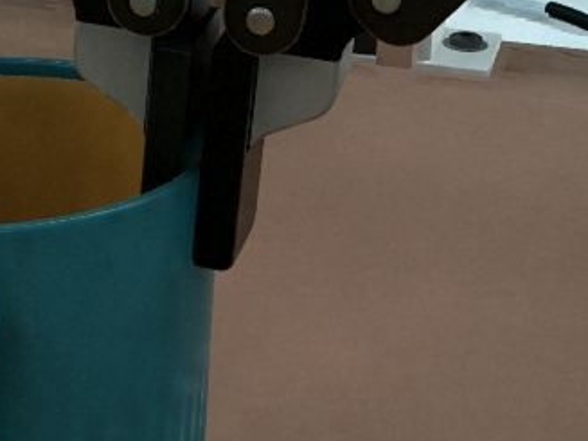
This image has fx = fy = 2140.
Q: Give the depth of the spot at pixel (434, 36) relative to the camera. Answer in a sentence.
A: The spot at pixel (434, 36) appears at a camera distance of 724 mm.
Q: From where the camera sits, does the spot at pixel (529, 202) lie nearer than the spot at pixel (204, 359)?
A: Nope
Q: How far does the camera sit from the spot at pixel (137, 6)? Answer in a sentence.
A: The distance from the camera to the spot at pixel (137, 6) is 318 mm.
